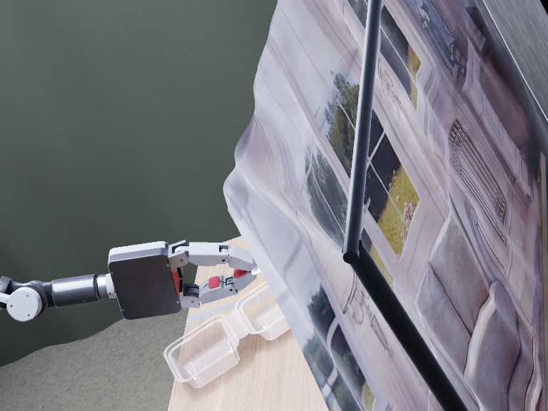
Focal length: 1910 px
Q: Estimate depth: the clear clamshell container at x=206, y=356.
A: 3.60 m
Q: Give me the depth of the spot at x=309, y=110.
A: 2.63 m
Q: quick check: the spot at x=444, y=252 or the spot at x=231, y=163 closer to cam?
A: the spot at x=444, y=252
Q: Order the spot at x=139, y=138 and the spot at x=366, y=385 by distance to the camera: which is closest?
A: the spot at x=366, y=385
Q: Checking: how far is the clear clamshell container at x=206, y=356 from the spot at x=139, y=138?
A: 1.62 m
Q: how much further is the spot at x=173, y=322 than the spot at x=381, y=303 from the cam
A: 3.19 m
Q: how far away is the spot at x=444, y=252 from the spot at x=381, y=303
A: 0.71 m
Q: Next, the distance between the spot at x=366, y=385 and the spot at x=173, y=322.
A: 3.03 m
